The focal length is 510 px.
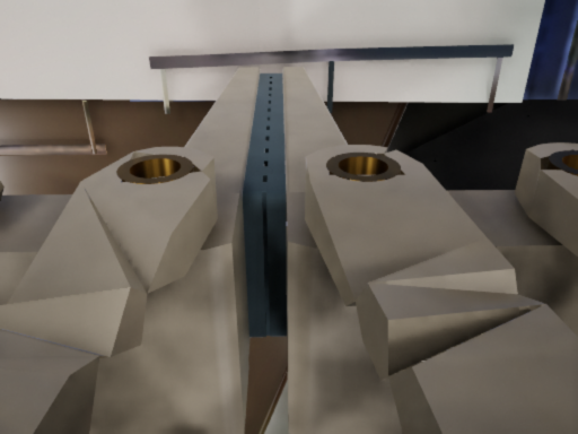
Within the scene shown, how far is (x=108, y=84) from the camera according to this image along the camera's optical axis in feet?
0.363

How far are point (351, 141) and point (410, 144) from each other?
2.719ft

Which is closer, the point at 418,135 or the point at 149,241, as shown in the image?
the point at 149,241

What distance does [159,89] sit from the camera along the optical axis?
0.112 m

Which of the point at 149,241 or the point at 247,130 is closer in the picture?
the point at 149,241

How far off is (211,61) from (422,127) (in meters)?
0.845

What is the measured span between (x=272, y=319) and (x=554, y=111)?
31.48 inches

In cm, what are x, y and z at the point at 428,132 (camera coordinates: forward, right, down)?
(90.7, 25.0, -15.1)

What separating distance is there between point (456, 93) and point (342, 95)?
0.025 m

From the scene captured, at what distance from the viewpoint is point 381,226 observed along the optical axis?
33mm

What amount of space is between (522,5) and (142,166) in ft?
0.313

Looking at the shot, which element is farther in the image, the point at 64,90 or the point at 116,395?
the point at 64,90

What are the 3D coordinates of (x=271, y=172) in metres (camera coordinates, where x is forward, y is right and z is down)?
(0.055, -0.002, -0.005)

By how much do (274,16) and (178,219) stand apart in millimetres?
83

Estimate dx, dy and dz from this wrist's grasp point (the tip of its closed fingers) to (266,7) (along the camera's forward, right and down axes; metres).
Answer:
(0.003, -0.001, -0.024)

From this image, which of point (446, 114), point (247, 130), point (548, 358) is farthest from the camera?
point (446, 114)

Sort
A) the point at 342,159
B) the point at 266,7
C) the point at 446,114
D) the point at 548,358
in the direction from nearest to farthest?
the point at 548,358, the point at 342,159, the point at 266,7, the point at 446,114

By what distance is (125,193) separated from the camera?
3.6 cm

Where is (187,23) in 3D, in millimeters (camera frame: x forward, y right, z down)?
(105, -21, -40)

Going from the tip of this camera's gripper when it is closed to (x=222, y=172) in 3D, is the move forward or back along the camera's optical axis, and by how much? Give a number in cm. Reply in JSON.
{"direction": "back", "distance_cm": 4.8}

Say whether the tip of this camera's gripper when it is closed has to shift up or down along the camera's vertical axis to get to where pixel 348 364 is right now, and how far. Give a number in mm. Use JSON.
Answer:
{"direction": "down", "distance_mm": 32}

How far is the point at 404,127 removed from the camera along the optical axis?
90.2 centimetres

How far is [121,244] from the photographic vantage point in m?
0.032

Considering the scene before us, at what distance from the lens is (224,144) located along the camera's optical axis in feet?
0.199

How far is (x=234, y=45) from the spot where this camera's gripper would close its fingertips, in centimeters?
2.0

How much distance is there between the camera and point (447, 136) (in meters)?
0.840

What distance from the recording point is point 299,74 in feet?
0.304
